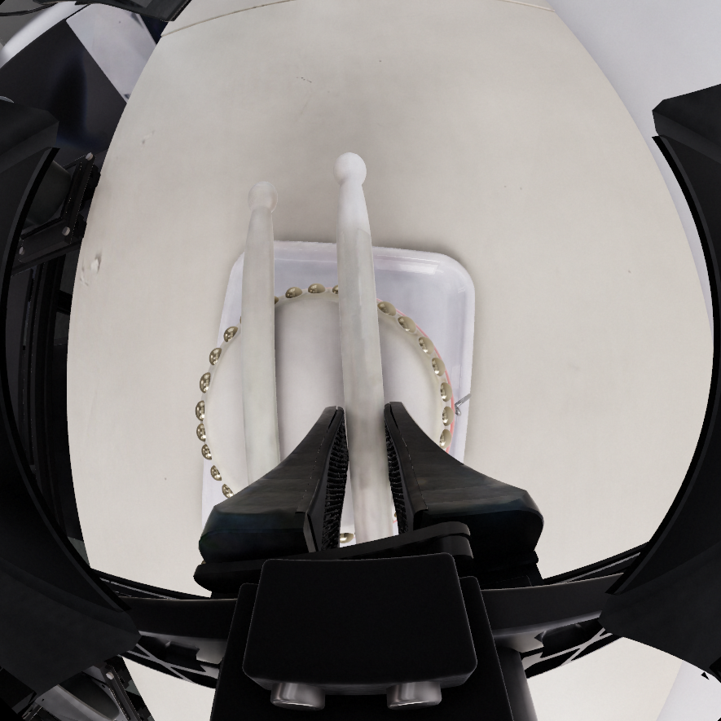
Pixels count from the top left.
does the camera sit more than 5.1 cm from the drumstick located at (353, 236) yes
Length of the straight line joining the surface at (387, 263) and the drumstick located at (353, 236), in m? 0.142
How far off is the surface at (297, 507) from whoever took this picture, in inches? 2.4
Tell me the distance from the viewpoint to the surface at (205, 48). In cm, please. 33.1
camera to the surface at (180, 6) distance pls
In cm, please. 9.3
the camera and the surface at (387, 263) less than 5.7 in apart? no
